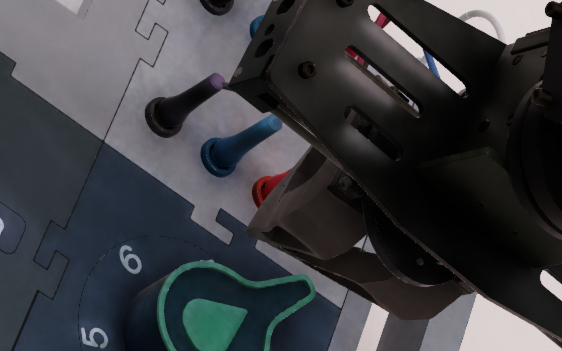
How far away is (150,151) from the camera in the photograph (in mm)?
908

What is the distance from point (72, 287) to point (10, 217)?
0.029 meters

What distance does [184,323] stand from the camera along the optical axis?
2.826ft

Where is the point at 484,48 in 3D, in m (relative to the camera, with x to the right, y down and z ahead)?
(0.057, -0.036, 0.791)

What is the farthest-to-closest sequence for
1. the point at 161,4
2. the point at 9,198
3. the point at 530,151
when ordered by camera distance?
the point at 161,4 → the point at 9,198 → the point at 530,151

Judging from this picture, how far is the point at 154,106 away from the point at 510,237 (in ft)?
0.573

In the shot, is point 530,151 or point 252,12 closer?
point 530,151

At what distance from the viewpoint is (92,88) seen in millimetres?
904

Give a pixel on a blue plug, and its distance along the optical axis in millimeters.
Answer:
(235, 149), 913 millimeters

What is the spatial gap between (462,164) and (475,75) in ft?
0.137

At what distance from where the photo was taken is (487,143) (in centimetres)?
76.8

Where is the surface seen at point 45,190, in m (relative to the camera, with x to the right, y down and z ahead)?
(-0.074, 0.005, 0.877)

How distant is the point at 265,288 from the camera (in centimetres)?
88.7

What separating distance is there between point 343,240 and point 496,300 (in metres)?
0.050

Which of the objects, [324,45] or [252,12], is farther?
[252,12]

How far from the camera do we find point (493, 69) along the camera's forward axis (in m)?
0.792

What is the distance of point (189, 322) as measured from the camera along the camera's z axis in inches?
33.97

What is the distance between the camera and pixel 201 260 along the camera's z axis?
2.964 ft
